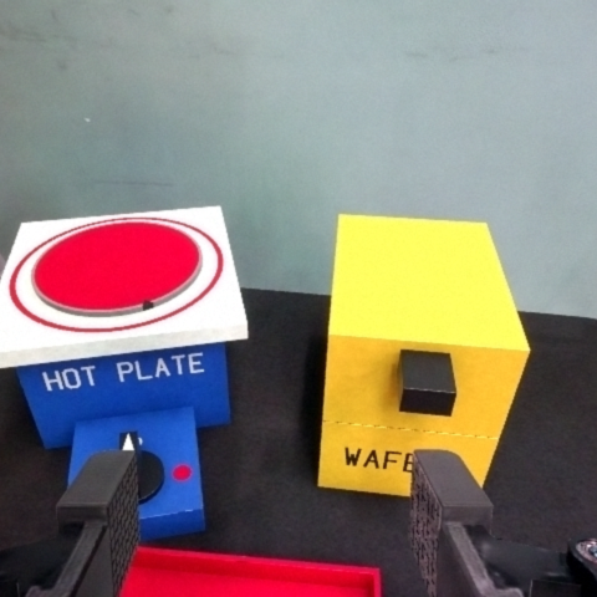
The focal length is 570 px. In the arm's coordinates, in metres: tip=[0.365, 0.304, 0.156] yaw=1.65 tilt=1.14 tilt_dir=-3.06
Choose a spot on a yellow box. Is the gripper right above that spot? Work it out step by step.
Yellow box: pixel (401, 379)
Going straight down, the gripper lands: below the image
Gap right in the image ≈ 0.060 m
Gap up in the image ≈ 0.134 m
Image right, in the arm's axes = (cos(yaw), sin(yaw)) = (cos(1.65), sin(1.65)) = (-0.079, 0.997)
Image up, in the arm's axes = (-sin(yaw), cos(yaw)) = (-0.997, -0.079)
Move = gap right × image right + gap up × image up = 0.060 × (-0.079, 0.997) + 0.134 × (-0.997, -0.079) = (-0.138, 0.049) m
New position = tip + move = (0.365, 0.304) + (-0.138, 0.049) = (0.227, 0.353) m
Distance to move = √((-0.138)² + 0.049²) = 0.146 m
Lined up (within 0.02 m)? 0.146 ≥ 0.02, so no
